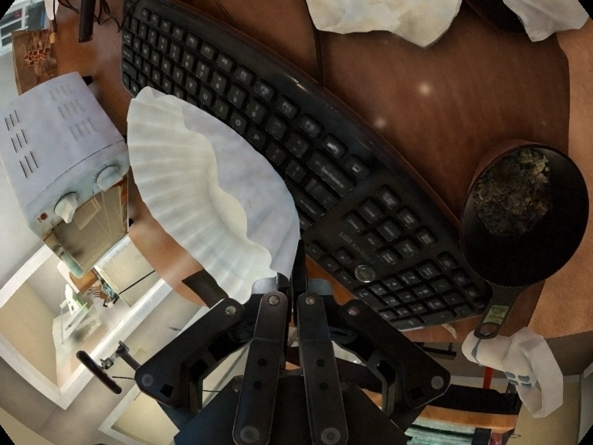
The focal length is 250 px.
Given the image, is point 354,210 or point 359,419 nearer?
point 359,419

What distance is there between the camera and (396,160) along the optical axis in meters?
0.13

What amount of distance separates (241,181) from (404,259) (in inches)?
5.37

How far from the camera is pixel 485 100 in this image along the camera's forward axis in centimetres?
9.8

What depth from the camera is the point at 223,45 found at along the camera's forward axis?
0.433 feet

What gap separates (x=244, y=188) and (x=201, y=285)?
1.229 feet

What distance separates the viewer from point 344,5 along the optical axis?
90 millimetres

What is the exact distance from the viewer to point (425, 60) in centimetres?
10.4

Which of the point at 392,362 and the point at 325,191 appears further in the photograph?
the point at 325,191

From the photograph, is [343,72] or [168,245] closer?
[343,72]

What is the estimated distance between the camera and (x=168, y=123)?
0.13m

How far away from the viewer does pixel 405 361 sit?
78 millimetres

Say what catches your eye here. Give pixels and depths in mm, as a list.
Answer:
- white vr controller [526, 348]: 115 mm
- black round container [561, 231]: 87 mm
- white toaster oven [54, 143]: 204 mm

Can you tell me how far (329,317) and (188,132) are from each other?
135 millimetres

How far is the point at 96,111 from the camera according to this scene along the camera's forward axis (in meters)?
0.26

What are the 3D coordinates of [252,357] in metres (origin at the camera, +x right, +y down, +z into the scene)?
(-0.016, 0.048, 0.079)

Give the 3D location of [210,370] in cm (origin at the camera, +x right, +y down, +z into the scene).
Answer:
(-4.0, 6.9, 9.6)

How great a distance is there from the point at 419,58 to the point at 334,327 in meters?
0.15
